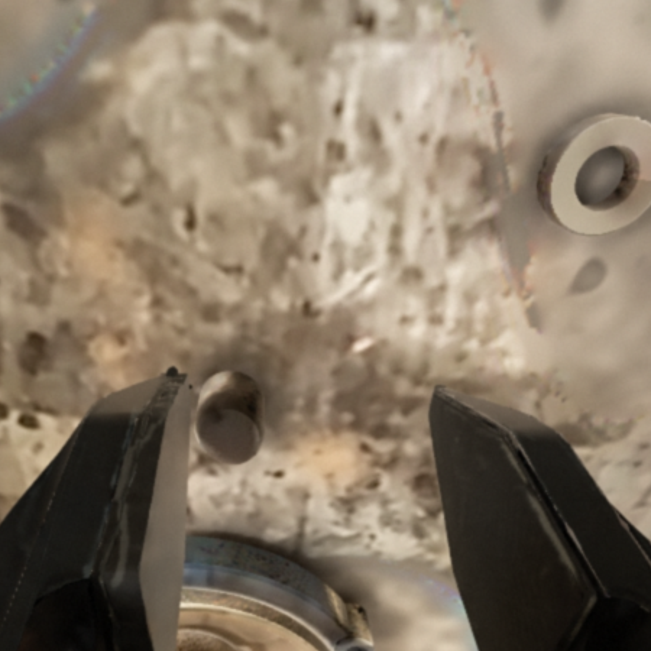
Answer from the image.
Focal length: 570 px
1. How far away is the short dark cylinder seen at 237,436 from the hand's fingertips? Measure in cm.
3.2
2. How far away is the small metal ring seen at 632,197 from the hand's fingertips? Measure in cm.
7.7
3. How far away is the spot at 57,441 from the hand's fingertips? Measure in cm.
8.1
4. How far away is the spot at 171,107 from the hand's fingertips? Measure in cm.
6.3
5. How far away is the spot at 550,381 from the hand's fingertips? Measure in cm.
7.4
